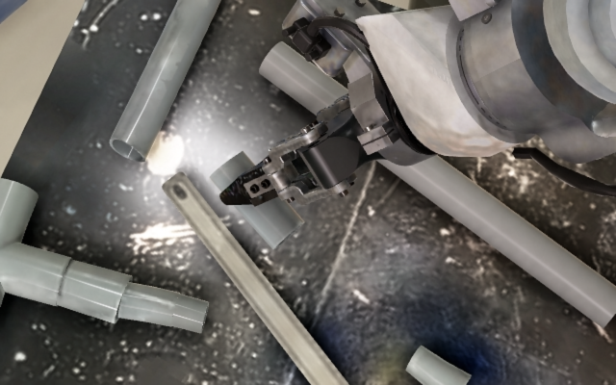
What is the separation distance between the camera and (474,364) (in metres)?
0.89

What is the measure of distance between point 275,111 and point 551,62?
31.2cm

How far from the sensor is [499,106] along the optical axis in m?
0.66

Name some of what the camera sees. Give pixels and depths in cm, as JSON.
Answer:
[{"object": "long gray pipe", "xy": [434, 186], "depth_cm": 90.4}, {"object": "small gray pipe stub", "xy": [426, 362], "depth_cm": 87.0}]

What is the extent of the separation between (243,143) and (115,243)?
11.0 cm

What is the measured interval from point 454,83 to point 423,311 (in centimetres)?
26.3

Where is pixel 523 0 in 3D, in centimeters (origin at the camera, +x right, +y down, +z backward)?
(10.2, -9.1, -65.7)

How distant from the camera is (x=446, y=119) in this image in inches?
26.82

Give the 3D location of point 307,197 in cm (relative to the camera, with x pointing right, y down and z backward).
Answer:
(0.0, 0.3, -76.1)

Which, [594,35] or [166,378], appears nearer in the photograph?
[594,35]

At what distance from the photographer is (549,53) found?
2.184ft

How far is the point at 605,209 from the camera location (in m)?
0.93

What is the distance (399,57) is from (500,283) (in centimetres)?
27.2

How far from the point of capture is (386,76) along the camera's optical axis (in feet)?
2.29

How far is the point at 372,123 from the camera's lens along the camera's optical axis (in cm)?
72.4

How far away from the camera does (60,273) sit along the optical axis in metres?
0.86

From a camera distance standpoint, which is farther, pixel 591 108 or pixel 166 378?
pixel 166 378
